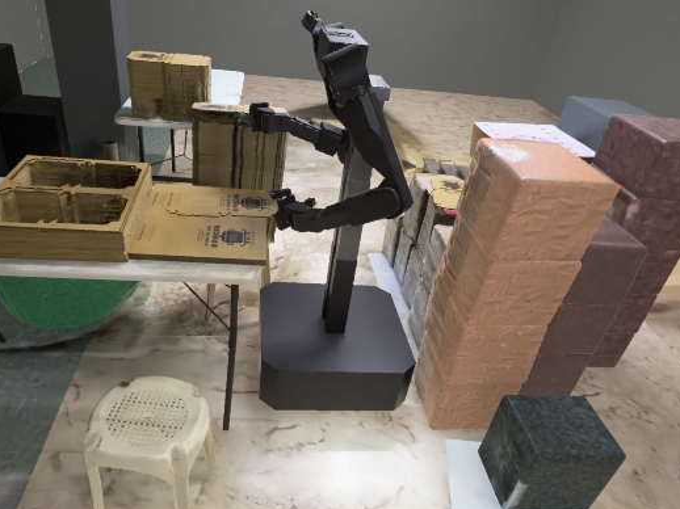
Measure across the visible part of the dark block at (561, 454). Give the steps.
Real size ≈ 48.2 cm
Endpoints: (479, 454), (626, 454)
Size in pixels = 626 - 479 = 147 px
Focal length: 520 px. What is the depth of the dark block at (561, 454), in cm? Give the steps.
Distance from the camera = focal length * real size / size in pixels = 520 * 48.2 / 147 = 170.5 cm
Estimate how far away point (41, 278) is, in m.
2.14
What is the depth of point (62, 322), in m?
2.32
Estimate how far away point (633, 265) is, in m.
1.91
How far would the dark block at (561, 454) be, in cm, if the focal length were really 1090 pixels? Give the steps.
Distance from the camera = focal length * real size / size in pixels = 1090 * 48.2 / 147 = 357.4 cm
